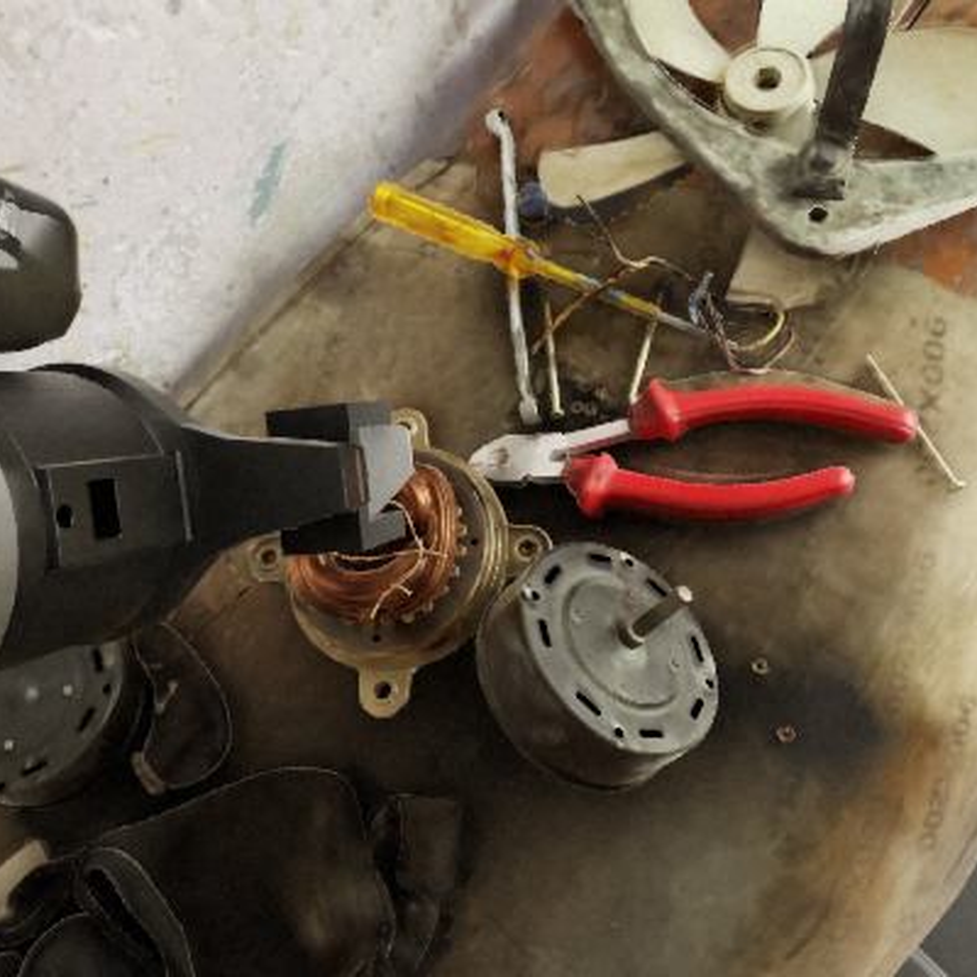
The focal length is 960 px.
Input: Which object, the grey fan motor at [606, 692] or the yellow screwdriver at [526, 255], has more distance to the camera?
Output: yellow screwdriver
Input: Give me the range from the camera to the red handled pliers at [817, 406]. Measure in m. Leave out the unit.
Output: 0.415
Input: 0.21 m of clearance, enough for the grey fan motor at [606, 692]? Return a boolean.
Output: True
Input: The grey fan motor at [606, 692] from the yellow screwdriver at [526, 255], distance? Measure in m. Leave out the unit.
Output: 0.228
